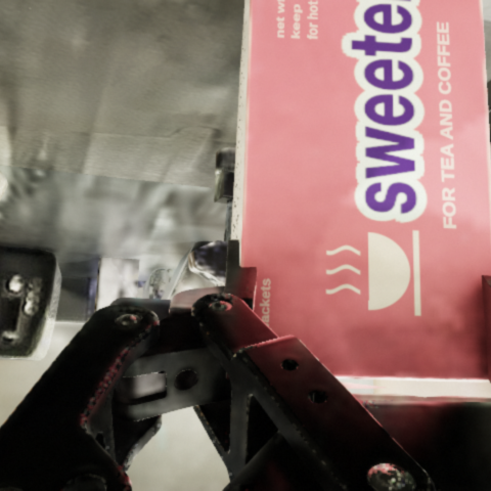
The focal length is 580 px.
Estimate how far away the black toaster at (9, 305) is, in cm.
95.5
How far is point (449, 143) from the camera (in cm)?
15.8
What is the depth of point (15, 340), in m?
0.955
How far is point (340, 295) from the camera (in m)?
0.148
